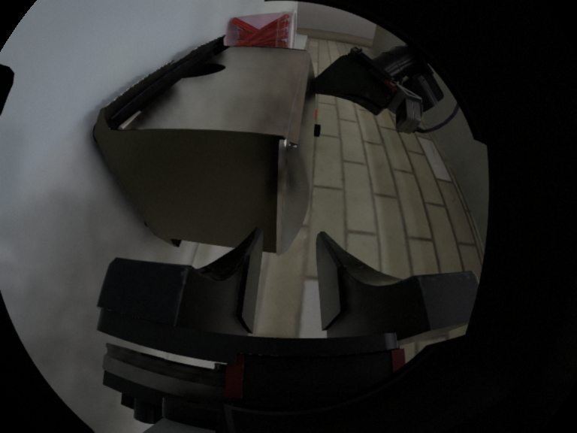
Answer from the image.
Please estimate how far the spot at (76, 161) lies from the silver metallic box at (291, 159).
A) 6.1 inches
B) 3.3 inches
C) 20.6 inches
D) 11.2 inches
A)
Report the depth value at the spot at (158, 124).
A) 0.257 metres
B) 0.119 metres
B)
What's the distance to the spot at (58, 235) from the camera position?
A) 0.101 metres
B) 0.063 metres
A)
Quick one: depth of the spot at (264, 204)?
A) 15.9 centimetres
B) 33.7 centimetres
A)
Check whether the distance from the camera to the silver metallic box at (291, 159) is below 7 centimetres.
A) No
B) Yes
A)
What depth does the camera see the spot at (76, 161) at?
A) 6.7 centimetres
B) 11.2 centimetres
B)
